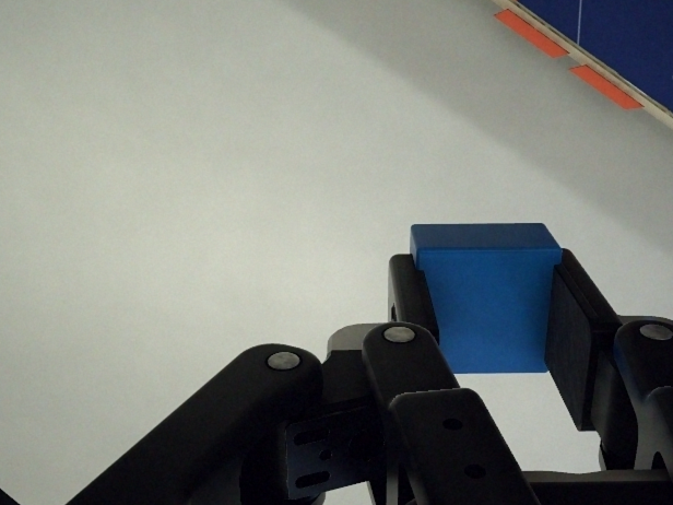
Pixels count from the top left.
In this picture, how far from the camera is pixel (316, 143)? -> about 0.288 meters
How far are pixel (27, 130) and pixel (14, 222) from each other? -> about 0.038 meters
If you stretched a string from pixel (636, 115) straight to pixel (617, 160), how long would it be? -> about 0.018 meters
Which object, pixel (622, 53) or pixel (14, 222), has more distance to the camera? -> pixel (14, 222)
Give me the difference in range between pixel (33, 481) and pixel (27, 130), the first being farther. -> about 0.070 meters
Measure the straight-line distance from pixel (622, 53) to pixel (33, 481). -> about 0.303 meters
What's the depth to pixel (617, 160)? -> about 0.292 meters
